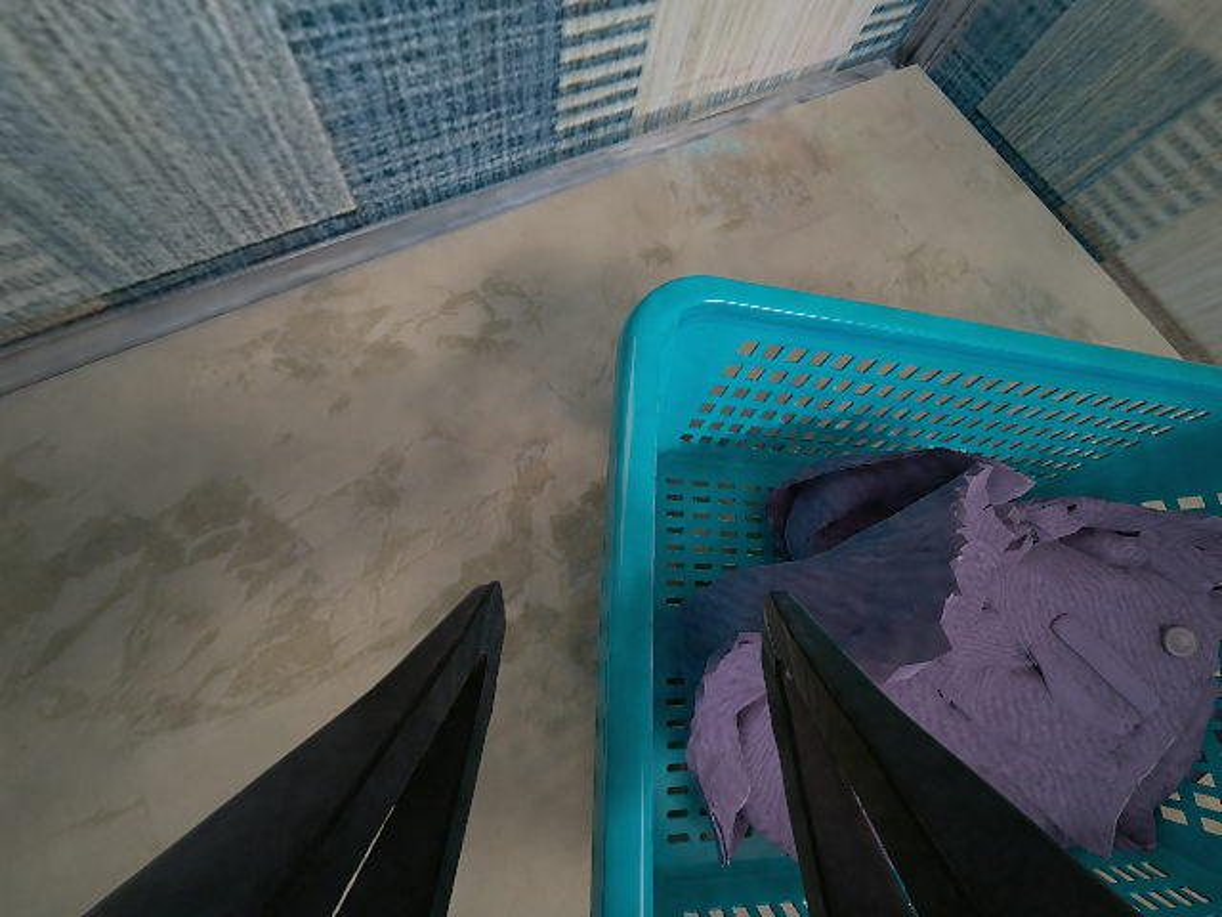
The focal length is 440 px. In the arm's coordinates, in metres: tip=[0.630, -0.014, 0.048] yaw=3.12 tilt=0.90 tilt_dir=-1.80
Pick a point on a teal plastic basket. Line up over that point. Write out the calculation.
Teal plastic basket: pixel (653, 396)
Where the gripper would land: (611, 606)
Error right in the picture ≈ 0.012 m
Error up in the picture ≈ 0.062 m
Picture right, in the arm's axes = (cos(yaw), sin(yaw)) = (cos(3.12), sin(3.12)) = (-1.000, 0.022)
Picture up, in the arm's axes = (-sin(yaw), cos(yaw)) = (-0.022, -1.000)
Move = error right × picture right + error up × picture up = 0.012 × (-1.000, 0.022) + 0.062 × (-0.022, -1.000) = (-0.013, -0.062) m
Target = tip + move = (0.630, -0.014) + (-0.013, -0.062) = (0.617, -0.076) m
Length of the move = √((-0.013)² + (-0.062)²) = 0.063 m
Lined up before the move (within 0.02 m)? 0.063 ≥ 0.02, so no
